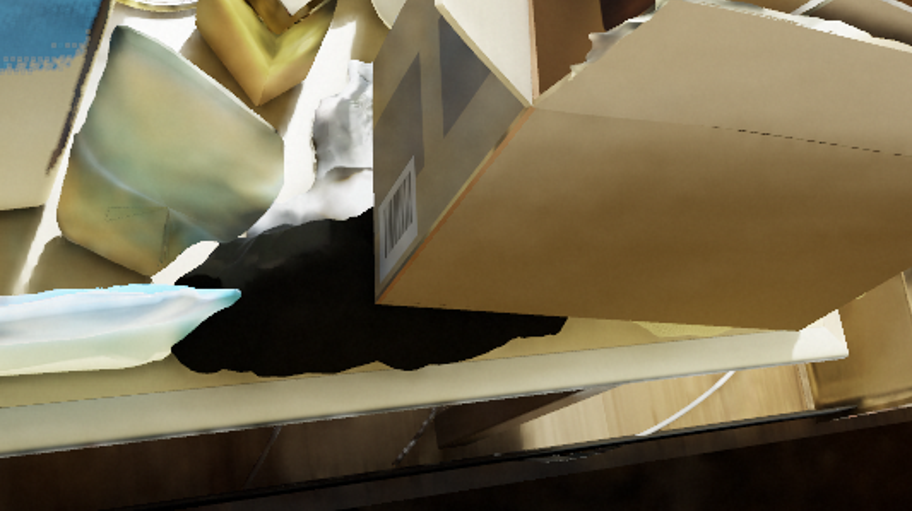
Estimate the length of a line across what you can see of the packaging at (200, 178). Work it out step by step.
True span ≈ 9.7 cm
Endpoints: (82, 126), (268, 209)
Span in pixels = √((268 − 82)² + (209 − 126)²) = 204 px
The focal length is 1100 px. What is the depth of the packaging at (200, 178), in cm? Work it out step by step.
Depth = focal length × true span ÷ span in pixels = 1100 × 9.7 ÷ 204 = 52.3 cm
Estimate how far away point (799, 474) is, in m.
1.813
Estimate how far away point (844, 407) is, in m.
1.732
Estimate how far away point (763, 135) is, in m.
0.475
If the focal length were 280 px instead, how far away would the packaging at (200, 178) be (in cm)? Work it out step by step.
Depth = focal length × true span ÷ span in pixels = 280 × 9.7 ÷ 204 = 13.3 cm
